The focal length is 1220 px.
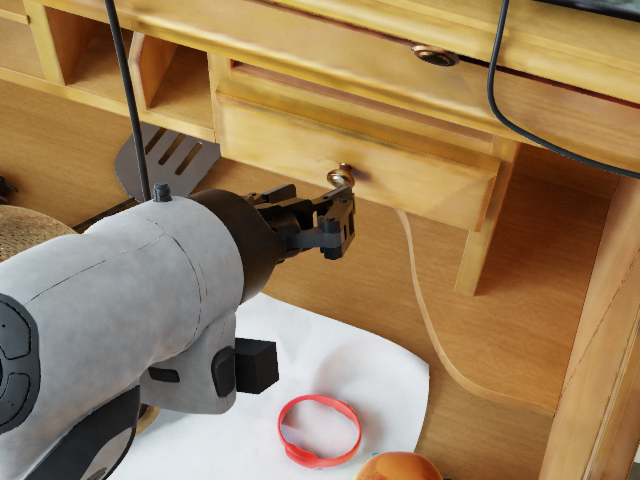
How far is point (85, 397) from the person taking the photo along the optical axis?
2.011ft

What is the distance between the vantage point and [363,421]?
39.94 inches

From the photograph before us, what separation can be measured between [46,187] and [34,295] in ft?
1.80

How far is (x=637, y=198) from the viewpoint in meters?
0.89

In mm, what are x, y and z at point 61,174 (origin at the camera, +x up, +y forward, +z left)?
(60, 1127, 238)

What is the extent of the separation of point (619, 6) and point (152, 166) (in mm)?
548

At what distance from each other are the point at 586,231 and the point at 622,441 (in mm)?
409

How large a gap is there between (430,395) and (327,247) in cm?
30.1

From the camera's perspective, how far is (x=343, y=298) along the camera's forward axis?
1.07 metres

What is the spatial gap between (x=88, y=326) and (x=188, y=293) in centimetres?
8.2

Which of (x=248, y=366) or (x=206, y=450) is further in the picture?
(x=206, y=450)

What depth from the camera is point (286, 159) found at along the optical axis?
0.93 meters

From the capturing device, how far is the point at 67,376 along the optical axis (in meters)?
0.59

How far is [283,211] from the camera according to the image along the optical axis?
2.603ft

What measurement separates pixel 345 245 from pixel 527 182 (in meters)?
0.37

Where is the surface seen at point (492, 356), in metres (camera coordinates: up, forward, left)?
(-0.098, 1.027, -0.145)

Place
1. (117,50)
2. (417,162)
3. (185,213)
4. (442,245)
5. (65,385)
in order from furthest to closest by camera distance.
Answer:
(442,245), (417,162), (117,50), (185,213), (65,385)

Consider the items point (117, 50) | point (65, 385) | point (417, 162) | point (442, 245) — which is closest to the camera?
point (65, 385)

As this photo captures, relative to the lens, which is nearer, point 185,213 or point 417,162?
point 185,213

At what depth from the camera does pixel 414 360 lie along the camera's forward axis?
1.03 m

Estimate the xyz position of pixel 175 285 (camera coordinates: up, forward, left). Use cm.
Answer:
(-2.5, 66.3, 7.8)

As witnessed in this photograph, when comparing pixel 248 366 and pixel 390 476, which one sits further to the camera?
pixel 390 476

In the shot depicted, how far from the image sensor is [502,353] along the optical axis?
1028mm
